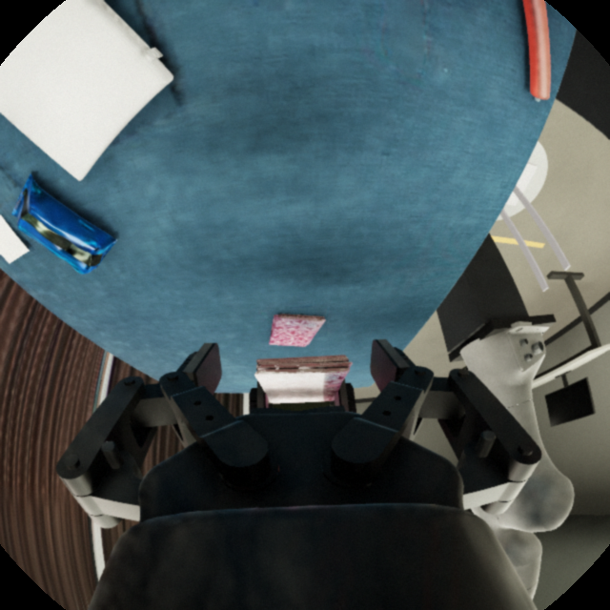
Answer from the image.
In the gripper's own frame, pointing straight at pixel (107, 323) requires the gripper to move down.
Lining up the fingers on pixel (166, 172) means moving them 8.7 cm left and 11.4 cm up.
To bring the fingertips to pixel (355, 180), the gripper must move 4.2 cm right, 10.5 cm up and 4.3 cm forward.
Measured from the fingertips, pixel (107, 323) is 35.2 cm away.
